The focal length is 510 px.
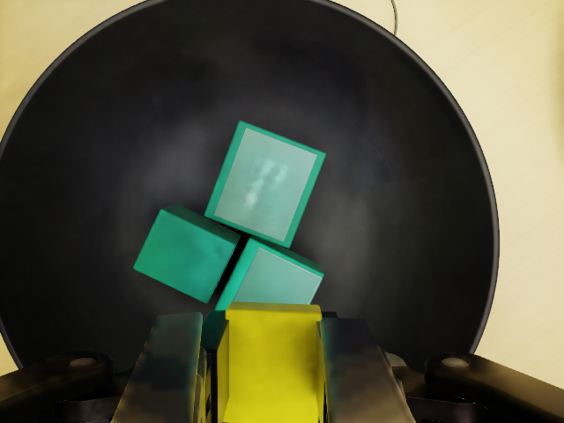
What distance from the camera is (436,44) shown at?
0.228m

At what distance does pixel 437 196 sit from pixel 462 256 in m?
0.025

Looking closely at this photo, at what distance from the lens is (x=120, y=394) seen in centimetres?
10.0

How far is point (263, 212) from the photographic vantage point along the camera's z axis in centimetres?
20.0

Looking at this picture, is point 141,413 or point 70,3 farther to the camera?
point 70,3

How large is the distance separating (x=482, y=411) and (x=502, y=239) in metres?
0.151

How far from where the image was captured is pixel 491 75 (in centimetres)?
22.9

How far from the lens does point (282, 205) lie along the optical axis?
0.199 metres

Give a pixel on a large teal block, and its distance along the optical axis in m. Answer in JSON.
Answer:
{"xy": [267, 170], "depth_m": 0.198}

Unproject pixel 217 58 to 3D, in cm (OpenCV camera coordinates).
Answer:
(-2.6, -6.0, 20.1)

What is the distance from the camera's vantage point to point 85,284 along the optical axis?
0.210 meters

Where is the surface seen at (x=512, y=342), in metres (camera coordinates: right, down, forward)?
(0.108, 0.061, 0.238)

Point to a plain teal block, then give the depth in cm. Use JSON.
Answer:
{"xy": [191, 264], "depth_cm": 19.5}

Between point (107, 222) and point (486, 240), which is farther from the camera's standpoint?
point (107, 222)

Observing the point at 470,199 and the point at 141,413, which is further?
the point at 470,199

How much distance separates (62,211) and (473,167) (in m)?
0.155

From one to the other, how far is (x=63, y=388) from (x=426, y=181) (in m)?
0.150

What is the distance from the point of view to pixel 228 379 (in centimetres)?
14.0

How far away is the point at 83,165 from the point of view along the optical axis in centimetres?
20.4
